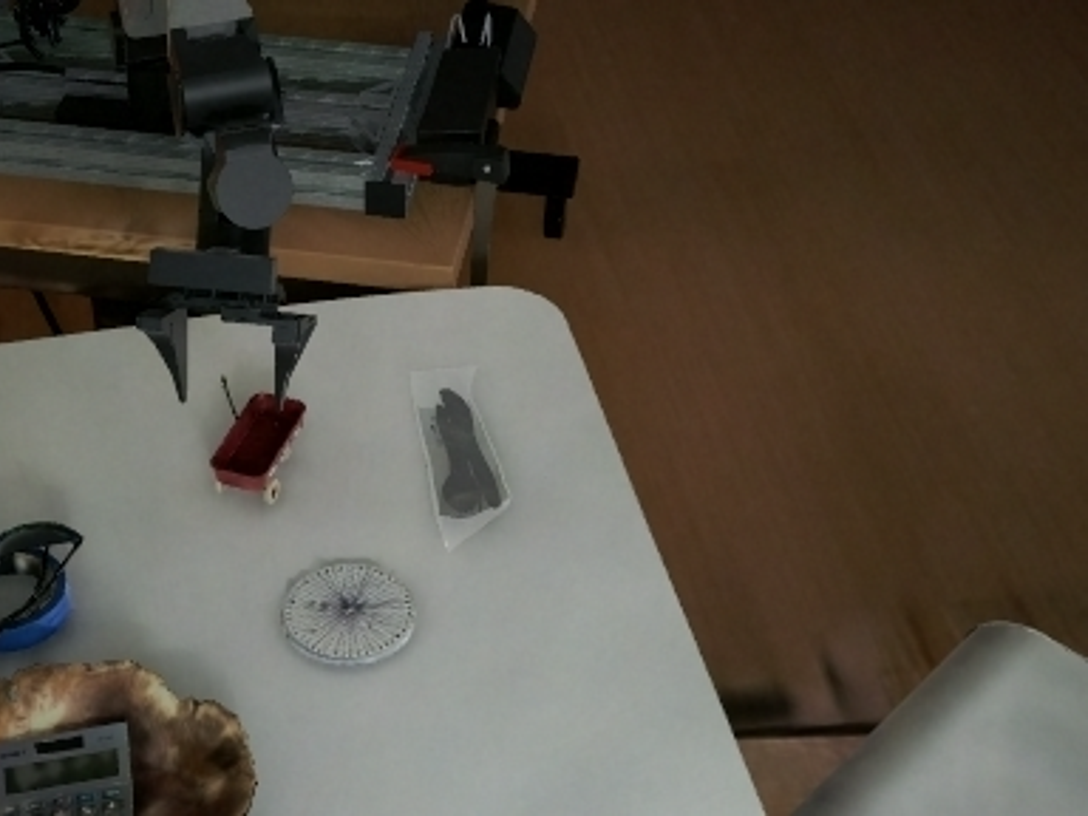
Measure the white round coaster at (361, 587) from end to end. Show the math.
Real span ~ 10.4 cm
Edge pixels: (281, 614), (416, 614)
Apparent span = 416 - 281 = 135 px
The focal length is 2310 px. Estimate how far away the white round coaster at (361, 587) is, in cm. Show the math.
Distance from the camera = focal length * real span / apparent span = 2310 * 10.4 / 135 = 178.0 cm
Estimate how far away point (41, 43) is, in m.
2.332
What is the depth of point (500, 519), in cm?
185.6
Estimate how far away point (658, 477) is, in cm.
297.2
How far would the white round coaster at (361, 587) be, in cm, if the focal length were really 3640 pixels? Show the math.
Distance from the camera = focal length * real span / apparent span = 3640 * 10.4 / 135 = 280.4 cm
